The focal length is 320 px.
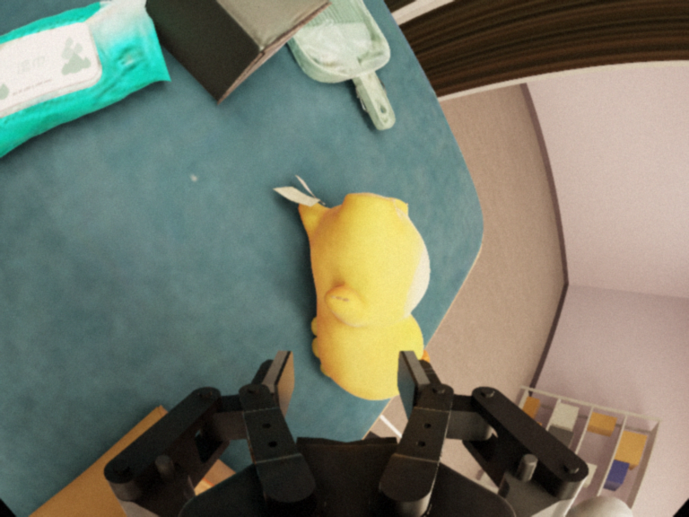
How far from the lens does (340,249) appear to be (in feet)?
0.797

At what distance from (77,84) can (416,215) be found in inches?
15.94

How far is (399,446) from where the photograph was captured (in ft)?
0.249

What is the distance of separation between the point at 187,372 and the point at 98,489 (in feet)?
0.448

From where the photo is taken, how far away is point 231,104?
0.840 ft

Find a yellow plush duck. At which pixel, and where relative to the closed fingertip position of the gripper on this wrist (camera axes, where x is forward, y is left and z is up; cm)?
[356, 291], offset (8.6, -0.8, 3.2)

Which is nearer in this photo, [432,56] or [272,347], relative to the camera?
[272,347]

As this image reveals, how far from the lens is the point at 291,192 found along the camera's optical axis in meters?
0.277

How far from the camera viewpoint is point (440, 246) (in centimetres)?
47.3

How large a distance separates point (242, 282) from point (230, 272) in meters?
0.015

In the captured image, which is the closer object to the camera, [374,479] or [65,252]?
[374,479]

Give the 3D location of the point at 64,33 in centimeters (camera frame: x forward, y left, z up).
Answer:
(11.9, 18.9, 15.1)

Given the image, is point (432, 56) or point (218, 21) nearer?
point (218, 21)

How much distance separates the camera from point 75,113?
15.5cm

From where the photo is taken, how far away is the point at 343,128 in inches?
13.33

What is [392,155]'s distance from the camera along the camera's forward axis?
392 mm

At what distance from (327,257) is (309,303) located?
0.303 ft

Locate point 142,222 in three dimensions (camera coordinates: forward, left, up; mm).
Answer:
(219, 159, 29)
